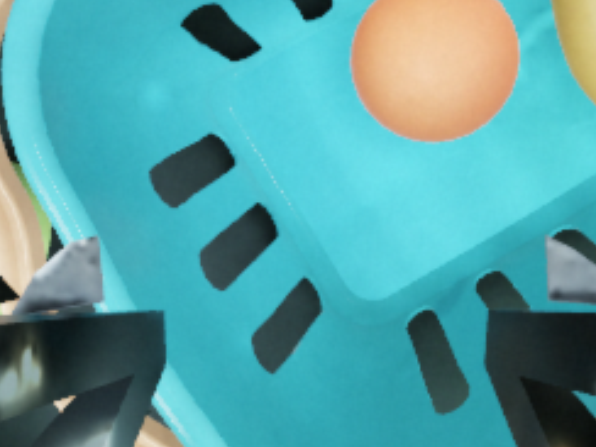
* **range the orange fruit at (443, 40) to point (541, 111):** 0.072 m
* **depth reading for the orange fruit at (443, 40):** 0.268 m
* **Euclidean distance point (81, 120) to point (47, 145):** 0.021 m
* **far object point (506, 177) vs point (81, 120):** point (506, 177)
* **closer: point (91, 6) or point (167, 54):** point (91, 6)
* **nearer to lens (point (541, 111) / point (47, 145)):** point (47, 145)
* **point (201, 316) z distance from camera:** 0.241 m
